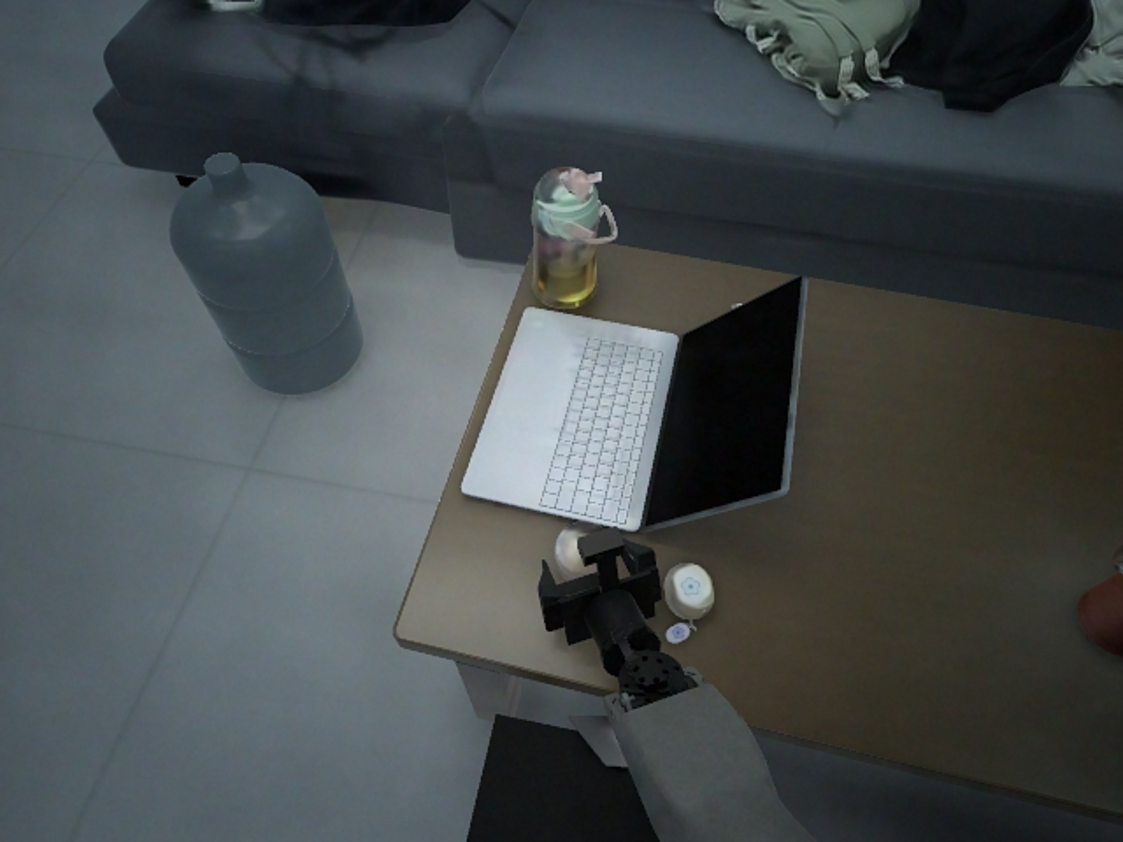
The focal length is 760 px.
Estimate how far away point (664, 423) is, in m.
1.028
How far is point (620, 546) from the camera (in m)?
0.762
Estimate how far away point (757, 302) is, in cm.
101.0
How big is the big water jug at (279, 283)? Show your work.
Physical size ≈ 49.5 cm
Opposite edges: (208, 158), (336, 382)
Size in pixels = sqrt((336 - 208)^2 + (382 - 158)^2) = 258 px
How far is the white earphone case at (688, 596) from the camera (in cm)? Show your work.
Physical size ≈ 7.4 cm
Opposite edges: (687, 563), (690, 627)
Size in pixels = sqrt((690 - 687)^2 + (627 - 563)^2) = 64 px
Distance from the camera = focal length * physical size / size in pixels = 760 * 7.4 / 64 = 87.9 cm
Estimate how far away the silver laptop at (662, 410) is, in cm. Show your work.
Physical size ≈ 41.3 cm
Opposite edges: (479, 433), (797, 394)
Size in pixels = sqrt((797 - 479)^2 + (433 - 394)^2) = 320 px
Distance from the camera = focal length * physical size / size in pixels = 760 * 41.3 / 320 = 98.1 cm
